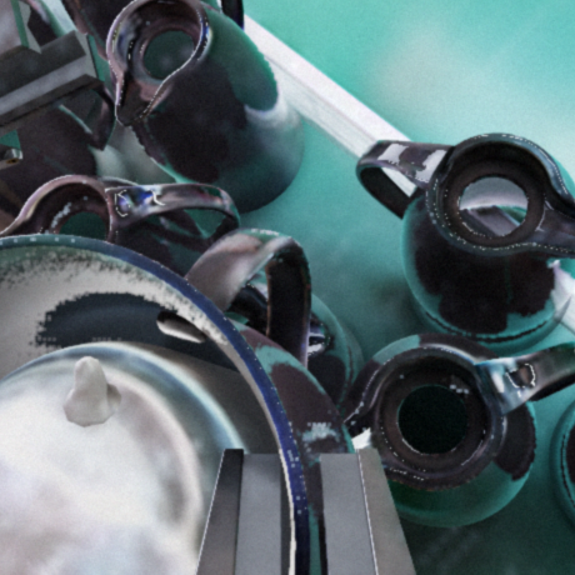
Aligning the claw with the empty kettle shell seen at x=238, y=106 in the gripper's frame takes 35 mm to the left and 3 mm up.
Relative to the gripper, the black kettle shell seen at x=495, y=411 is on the right.
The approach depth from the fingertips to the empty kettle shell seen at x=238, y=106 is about 421 mm.
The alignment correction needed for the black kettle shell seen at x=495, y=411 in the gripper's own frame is 110 mm to the right and 119 mm down.
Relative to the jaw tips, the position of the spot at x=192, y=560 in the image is lower.
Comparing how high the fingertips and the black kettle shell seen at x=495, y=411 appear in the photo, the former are lower.
